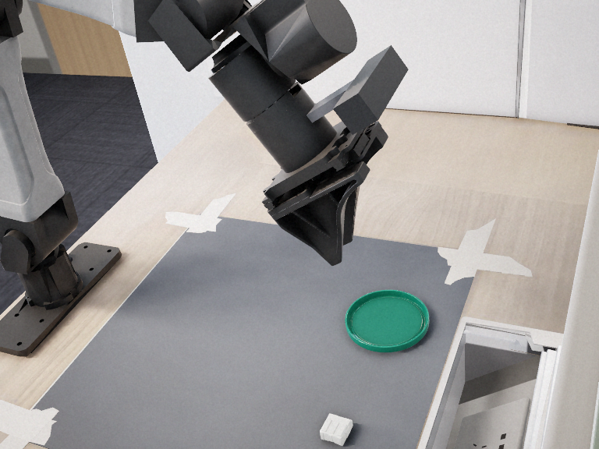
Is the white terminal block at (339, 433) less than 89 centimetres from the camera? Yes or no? Yes.
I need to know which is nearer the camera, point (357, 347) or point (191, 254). Point (357, 347).
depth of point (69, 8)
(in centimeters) About 58 centimetres.
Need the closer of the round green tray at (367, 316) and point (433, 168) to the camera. The round green tray at (367, 316).
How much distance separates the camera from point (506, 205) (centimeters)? About 92 centimetres.
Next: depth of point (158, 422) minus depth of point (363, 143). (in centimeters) About 12 centimetres.
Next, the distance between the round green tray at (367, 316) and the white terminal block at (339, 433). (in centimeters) About 17 centimetres.
